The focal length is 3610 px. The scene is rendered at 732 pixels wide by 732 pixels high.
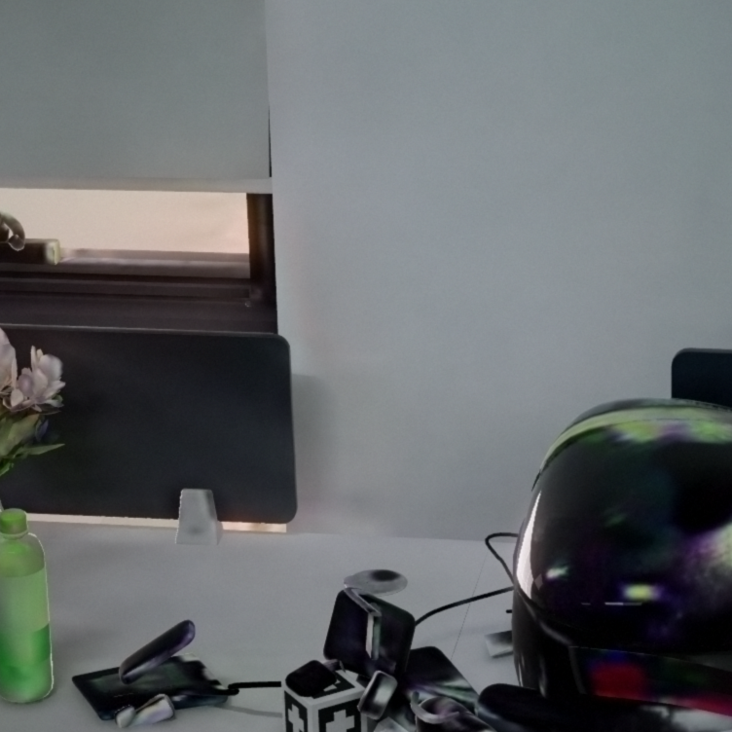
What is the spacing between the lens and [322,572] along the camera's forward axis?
13.581 ft

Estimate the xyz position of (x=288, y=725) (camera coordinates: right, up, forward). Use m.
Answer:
(-0.080, -0.373, 3.750)

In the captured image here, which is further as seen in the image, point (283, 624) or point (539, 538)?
point (283, 624)

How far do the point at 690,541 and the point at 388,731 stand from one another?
368mm

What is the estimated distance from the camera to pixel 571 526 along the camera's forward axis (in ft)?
12.248

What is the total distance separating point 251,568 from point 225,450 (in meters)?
0.143

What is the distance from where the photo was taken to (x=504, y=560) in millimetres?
4157

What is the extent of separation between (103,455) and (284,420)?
0.735 ft

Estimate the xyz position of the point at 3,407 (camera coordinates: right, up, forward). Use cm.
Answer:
(-40.7, -4.6, 406.2)

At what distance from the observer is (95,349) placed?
4.167 metres

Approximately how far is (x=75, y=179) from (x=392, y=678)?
0.956 metres

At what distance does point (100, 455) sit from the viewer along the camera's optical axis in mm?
4218

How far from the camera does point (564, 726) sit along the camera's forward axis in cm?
368.1

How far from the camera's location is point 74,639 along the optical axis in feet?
13.116

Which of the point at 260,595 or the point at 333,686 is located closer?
the point at 333,686

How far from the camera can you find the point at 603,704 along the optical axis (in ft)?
12.007

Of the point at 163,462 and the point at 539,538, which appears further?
the point at 163,462
